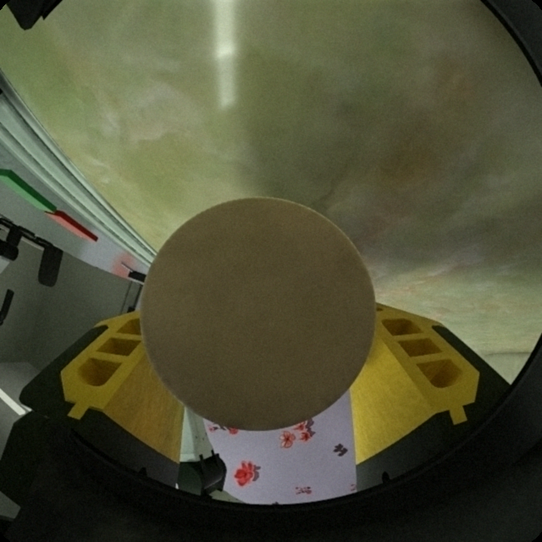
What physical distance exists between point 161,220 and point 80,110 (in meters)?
0.090

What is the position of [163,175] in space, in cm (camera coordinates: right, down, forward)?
(-4.3, -3.8, 9.3)

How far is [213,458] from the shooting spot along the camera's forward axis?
41.0cm

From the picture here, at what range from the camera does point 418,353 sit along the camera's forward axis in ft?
0.222

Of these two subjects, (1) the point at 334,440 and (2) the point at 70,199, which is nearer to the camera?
(2) the point at 70,199

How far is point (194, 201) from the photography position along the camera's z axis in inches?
4.34

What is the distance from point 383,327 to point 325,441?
36.44 inches

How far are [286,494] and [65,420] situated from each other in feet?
3.434

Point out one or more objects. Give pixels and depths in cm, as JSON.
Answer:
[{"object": "red block", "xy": [69, 222], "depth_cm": 18.5}, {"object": "green block", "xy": [28, 195], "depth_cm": 13.4}]

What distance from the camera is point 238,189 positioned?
0.091 m

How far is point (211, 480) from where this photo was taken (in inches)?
14.38

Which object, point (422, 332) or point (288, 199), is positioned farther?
point (288, 199)

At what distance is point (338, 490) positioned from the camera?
0.714 metres

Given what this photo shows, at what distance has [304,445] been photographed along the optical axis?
0.761 metres

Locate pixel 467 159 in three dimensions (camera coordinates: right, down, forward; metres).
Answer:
(0.046, -0.026, 0.044)

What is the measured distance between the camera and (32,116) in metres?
0.063

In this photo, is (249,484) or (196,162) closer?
(196,162)

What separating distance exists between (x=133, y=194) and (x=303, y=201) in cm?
9.0
